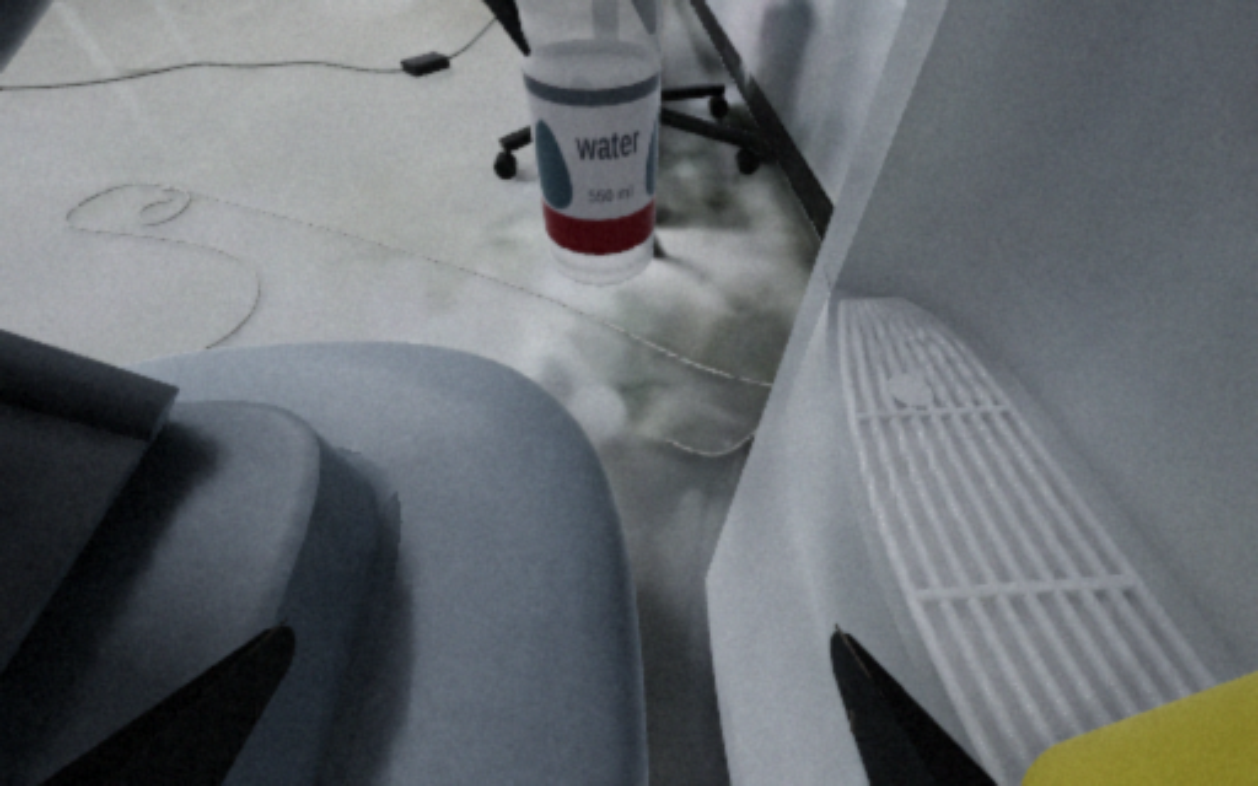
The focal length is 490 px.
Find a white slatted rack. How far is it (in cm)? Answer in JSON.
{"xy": [1028, 632], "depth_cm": 11.7}
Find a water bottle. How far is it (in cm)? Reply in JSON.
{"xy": [586, 114], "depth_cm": 20.7}
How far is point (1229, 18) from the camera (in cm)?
10.4
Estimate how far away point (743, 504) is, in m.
0.355
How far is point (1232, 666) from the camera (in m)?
0.112
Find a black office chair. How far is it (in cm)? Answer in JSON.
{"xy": [684, 121], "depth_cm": 108.2}
